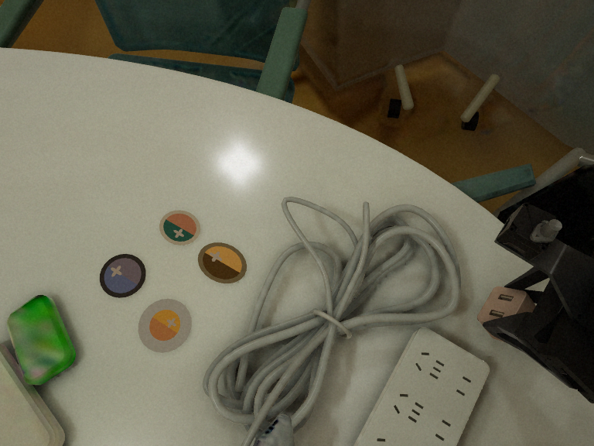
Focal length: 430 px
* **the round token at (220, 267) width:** 0.05 m
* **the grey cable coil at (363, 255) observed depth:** 0.40 m
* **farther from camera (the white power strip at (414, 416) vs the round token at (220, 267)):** the round token
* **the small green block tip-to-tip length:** 0.08 m
